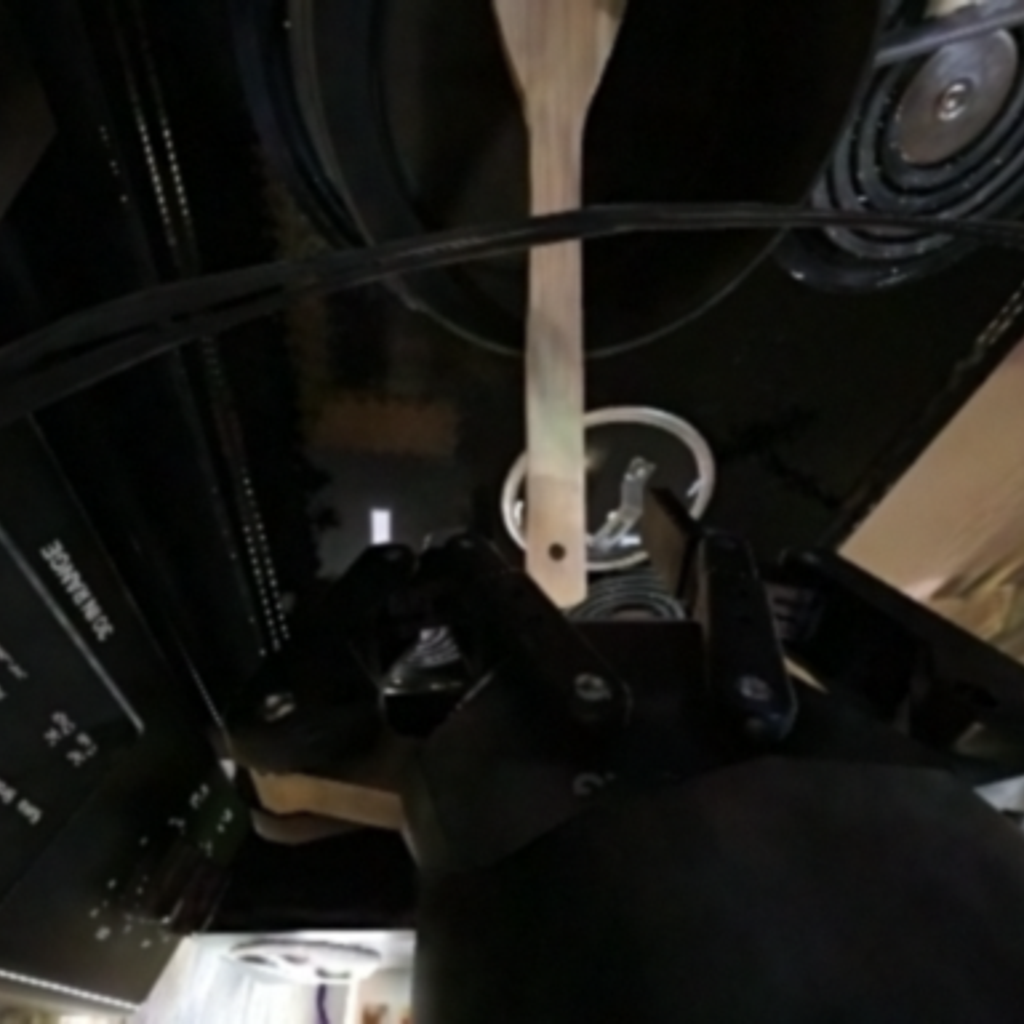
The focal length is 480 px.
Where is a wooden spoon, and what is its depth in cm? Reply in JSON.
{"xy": [550, 462], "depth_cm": 20.3}
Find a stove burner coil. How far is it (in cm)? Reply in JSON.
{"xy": [937, 102], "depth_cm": 24.4}
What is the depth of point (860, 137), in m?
0.25
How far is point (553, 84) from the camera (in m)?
0.19
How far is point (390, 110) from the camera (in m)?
0.24
